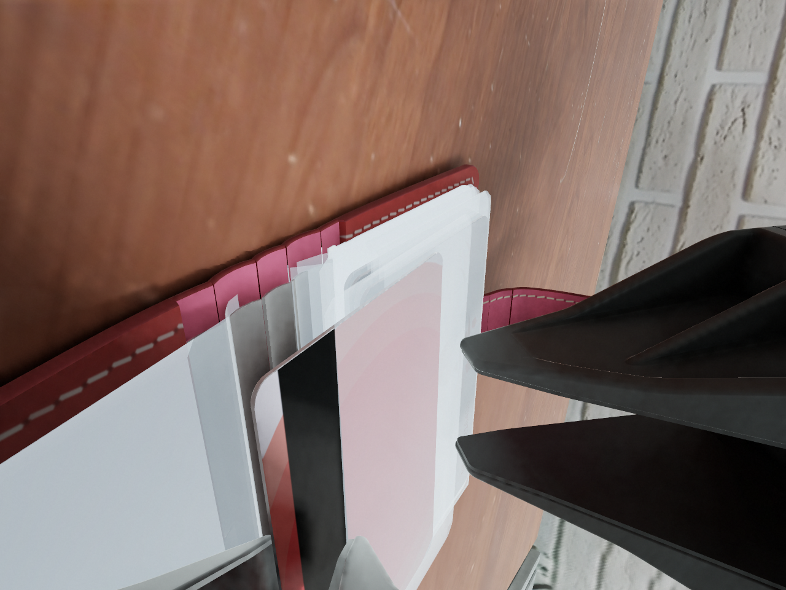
| fingertips to point (238,55) along approach axis (cm) | 1.4 |
| point (344,126) lateral offset from jaws (cm; use signs: + is left) | -0.4 |
| point (271,111) distance (gripper tips) (cm) | 7.2 |
| point (344,126) forward separation from fingertips along the tool axis (cm) | 3.4 |
| horizontal and vertical gripper correction for point (238,55) (cm; count left and up as positive) | [0.8, 7.7] |
| EE-frame vertical error point (344,126) (cm; use signs: + is up) | 6.6 |
